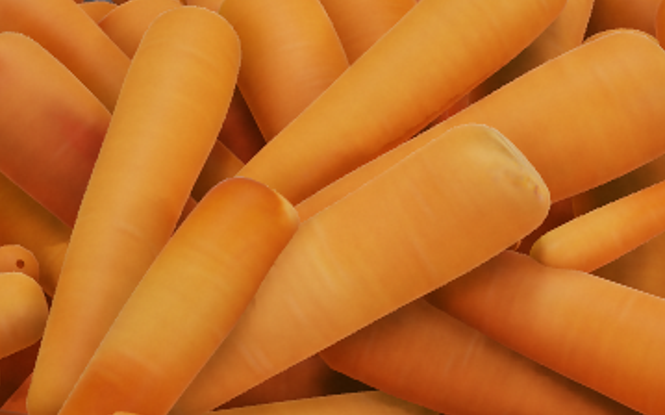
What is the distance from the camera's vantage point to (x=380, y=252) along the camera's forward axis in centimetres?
62.6

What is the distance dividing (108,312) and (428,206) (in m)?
0.116

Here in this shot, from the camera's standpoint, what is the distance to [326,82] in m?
0.733

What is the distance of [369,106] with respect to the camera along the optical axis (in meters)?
0.693

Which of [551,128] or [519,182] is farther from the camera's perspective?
[551,128]

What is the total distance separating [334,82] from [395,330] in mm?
106

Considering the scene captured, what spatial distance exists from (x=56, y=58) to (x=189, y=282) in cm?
16.7

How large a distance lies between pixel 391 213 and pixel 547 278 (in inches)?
2.47

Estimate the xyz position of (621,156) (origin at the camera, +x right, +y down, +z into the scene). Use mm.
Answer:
(104, -18, 677)

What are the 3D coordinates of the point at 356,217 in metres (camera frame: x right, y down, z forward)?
(0.008, 0.003, 0.630)

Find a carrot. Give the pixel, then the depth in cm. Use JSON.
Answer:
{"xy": [225, 223], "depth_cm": 62.2}

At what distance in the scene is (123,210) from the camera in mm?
666

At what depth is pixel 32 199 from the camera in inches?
28.89

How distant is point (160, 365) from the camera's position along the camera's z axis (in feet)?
1.982

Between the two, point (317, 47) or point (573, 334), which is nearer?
point (573, 334)

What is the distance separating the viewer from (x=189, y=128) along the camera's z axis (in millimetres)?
694

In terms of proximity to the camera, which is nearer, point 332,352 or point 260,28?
point 332,352

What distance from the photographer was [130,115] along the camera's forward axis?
0.693m
